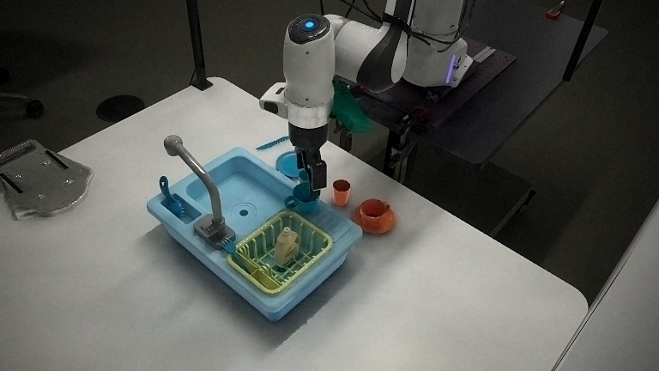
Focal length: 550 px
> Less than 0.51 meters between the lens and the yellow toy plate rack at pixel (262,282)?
No
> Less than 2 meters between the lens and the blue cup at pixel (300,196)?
Yes
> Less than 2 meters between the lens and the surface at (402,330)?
Yes
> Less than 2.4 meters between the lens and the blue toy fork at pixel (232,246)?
Yes
